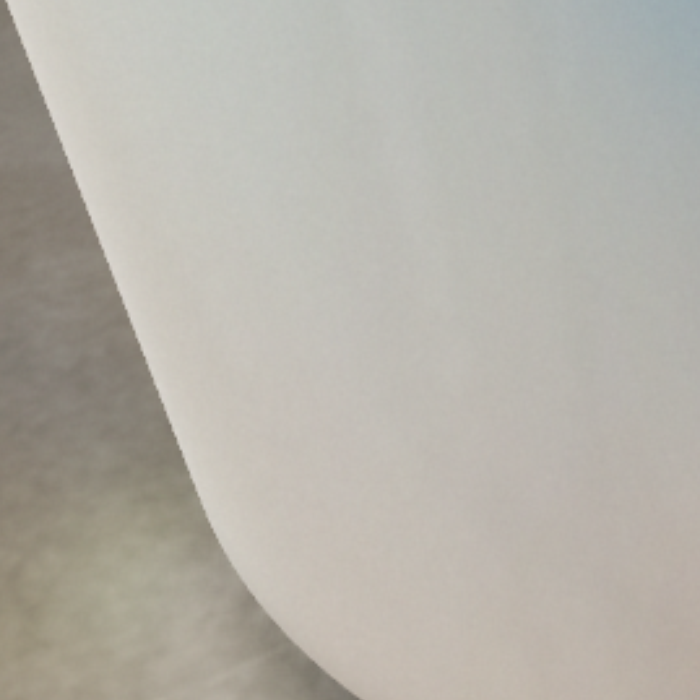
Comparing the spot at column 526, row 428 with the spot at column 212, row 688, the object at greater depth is the spot at column 212, row 688.
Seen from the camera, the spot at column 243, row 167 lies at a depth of 18 centimetres.
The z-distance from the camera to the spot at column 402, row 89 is 16 centimetres.
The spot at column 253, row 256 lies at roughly 19 centimetres from the camera.
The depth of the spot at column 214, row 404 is 23 centimetres.
